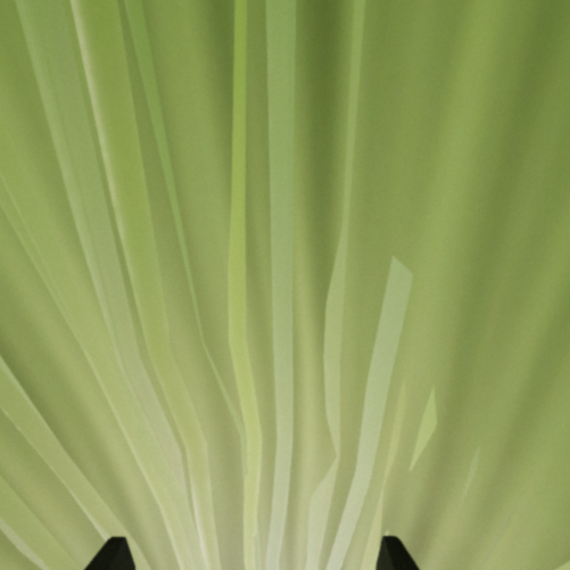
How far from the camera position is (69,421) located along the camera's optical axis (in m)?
0.088

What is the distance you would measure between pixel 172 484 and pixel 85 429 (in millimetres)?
31

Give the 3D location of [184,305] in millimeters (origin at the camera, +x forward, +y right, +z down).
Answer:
(93, -18, 5)

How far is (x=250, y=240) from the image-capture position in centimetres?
8.5

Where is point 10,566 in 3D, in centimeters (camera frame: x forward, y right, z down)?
(7.7, -4.6, 4.7)

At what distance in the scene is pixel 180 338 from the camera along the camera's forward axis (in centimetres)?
9.7

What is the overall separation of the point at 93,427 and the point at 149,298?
0.029m

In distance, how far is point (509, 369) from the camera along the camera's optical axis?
2.43 inches

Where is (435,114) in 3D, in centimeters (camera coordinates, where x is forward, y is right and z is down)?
(6.1, 1.6, -1.8)

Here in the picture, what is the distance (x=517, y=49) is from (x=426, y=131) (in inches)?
0.51

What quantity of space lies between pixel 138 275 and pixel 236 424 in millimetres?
47

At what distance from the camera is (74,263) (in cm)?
8.0

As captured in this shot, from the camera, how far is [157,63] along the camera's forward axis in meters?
0.071

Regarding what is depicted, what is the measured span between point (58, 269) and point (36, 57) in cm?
2.7

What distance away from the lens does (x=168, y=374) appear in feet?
0.322

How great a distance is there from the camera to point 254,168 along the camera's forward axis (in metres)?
0.078

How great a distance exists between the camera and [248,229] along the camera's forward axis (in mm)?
84
